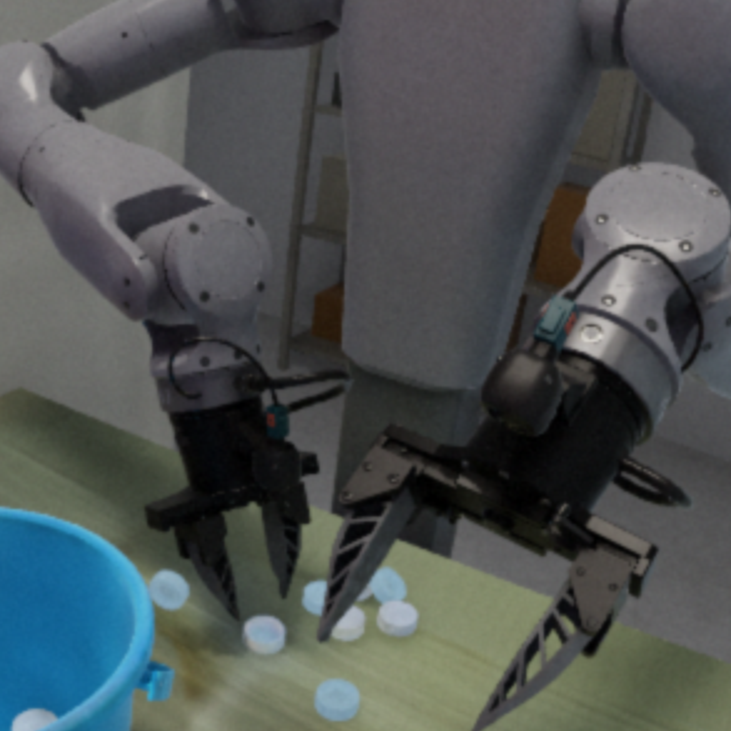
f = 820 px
[request] From the camera, how far is point (133, 575)? Use a full sentence.
[reply] From where the picture was taken, point (133, 575) is about 40.3 centimetres away.
[request] What distance separates point (140, 28) from point (123, 91)? Use a full sentence.
[reply] Measured in 3D, the distance from point (140, 28) to point (123, 91) is 6.5 centimetres.
[request] I'm trying to figure out if point (123, 91) or point (639, 467) is closer to the camera. Which? Use a full sentence.
[reply] In the comparison between point (123, 91) and point (639, 467), the closer to the camera is point (639, 467).
[request] What's nearer the camera in this picture, point (113, 255) or point (16, 125)? Use a full sentence.
[reply] In the depth comparison of point (113, 255) and point (16, 125), the closer one is point (113, 255).
[request] Range to point (385, 268)? Use a full sentence.
[reply] In camera coordinates, point (385, 268) has a depth of 72.6 centimetres.
[request] Please compute the straight-line distance between point (133, 575) and point (113, 255). Use a full sentence.
[reply] The straight-line distance between point (133, 575) and point (113, 255) is 22.8 centimetres.
[request] What's the depth to point (140, 28)? Use a full sentence.
[reply] The distance between the camera and point (140, 28) comes out to 68.8 centimetres.
